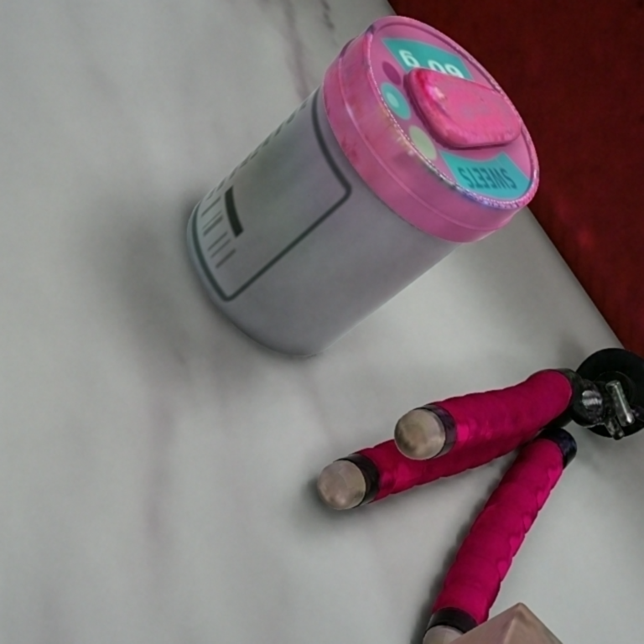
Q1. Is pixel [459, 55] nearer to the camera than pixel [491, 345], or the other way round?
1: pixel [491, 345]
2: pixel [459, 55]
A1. 2: pixel [459, 55]

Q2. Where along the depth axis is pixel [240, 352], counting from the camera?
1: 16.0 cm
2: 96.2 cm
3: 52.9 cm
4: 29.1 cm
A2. 3: 52.9 cm

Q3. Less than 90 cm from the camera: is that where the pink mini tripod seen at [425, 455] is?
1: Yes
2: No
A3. 1: Yes

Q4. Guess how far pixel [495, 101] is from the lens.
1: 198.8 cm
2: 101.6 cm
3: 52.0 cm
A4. 3: 52.0 cm

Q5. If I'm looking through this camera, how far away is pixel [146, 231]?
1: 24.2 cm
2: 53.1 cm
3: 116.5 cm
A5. 2: 53.1 cm

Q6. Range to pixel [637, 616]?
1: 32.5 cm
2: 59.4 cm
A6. 2: 59.4 cm

